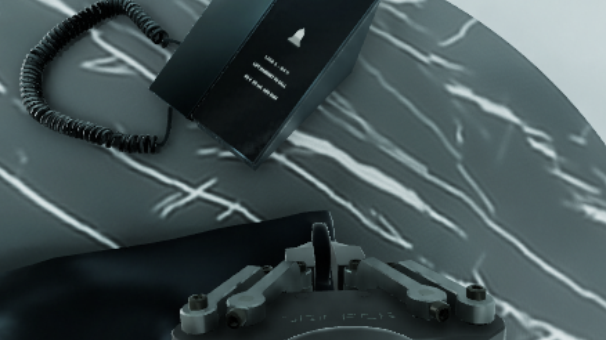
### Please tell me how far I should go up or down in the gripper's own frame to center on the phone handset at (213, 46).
Up by 128 mm

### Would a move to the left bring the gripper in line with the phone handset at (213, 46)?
Yes

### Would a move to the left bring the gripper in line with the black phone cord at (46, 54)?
Yes

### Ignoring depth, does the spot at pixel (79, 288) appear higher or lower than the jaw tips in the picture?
Lower

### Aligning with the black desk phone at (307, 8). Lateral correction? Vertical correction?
Left by 4 mm; up by 157 mm

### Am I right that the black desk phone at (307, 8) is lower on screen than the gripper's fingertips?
No

